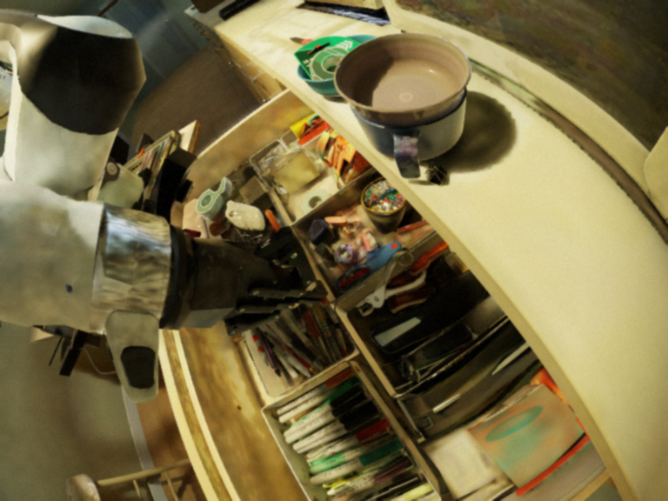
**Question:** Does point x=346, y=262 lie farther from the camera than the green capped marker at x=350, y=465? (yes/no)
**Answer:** yes

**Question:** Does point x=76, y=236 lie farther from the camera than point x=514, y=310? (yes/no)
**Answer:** no

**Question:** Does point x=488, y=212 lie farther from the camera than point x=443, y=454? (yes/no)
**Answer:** no

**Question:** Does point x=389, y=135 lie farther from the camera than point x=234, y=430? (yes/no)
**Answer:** no

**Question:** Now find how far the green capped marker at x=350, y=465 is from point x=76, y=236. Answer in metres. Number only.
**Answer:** 0.364

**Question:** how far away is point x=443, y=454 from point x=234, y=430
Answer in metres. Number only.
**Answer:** 0.269

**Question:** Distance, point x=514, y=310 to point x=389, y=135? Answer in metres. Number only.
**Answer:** 0.167

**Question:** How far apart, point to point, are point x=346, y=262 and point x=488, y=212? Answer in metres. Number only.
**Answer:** 0.255

